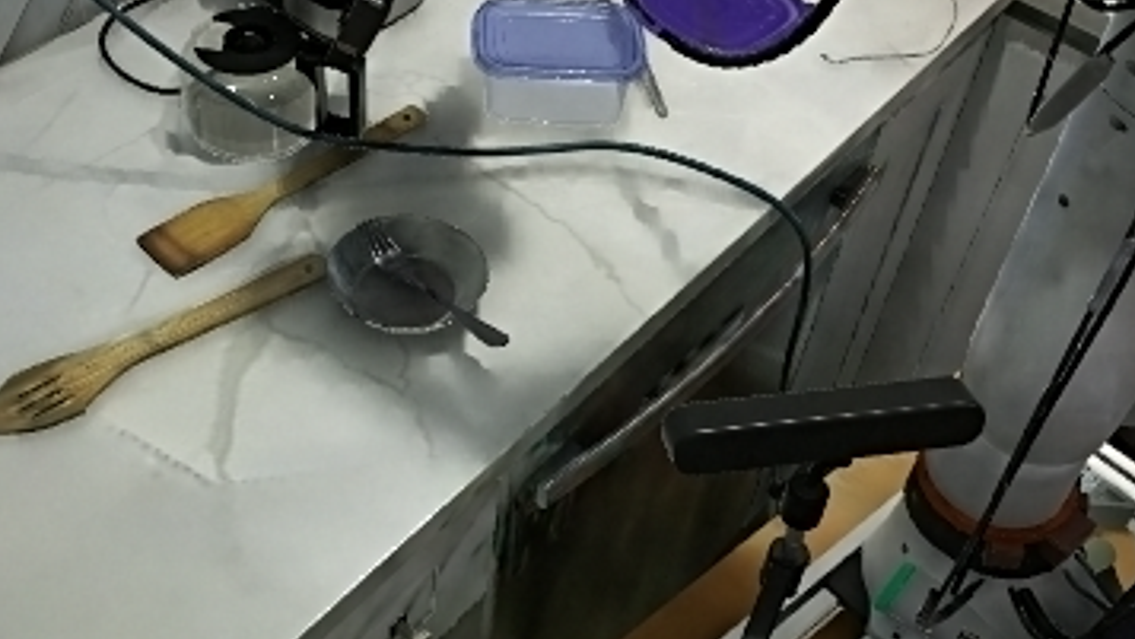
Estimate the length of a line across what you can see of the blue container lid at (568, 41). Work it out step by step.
Actual size ≈ 16.2 cm
Edges: (470, 41), (645, 41)
Size in pixels = 645 - 470 = 175 px
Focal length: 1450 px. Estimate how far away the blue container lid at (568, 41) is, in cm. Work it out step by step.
Distance from the camera = focal length * actual size / size in pixels = 1450 * 16.2 / 175 = 134.2 cm
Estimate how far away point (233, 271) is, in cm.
120.8
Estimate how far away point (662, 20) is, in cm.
148.4
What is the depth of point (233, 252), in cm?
122.2
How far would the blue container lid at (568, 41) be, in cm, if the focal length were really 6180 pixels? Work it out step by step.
Distance from the camera = focal length * actual size / size in pixels = 6180 * 16.2 / 175 = 572.1 cm
